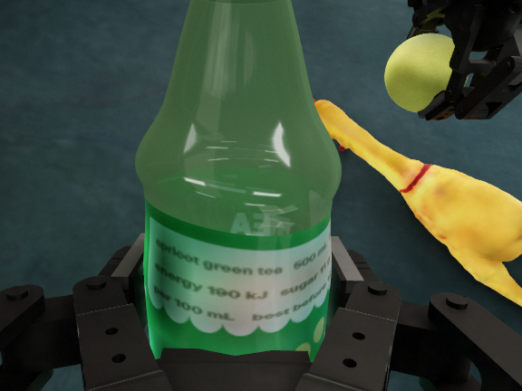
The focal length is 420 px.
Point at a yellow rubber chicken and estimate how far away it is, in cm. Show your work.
Pixel: (463, 209)
Opposite edges: (428, 230), (477, 179)
Apparent size = sqrt((477 - 428)^2 + (230 - 179)^2) = 71 px
Physical size: about 6.6 cm
Depth = focal length * physical size / apparent size = 420 * 6.6 / 71 = 39.0 cm
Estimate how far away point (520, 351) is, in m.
0.087
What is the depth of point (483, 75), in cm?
31.2
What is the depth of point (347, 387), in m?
0.066
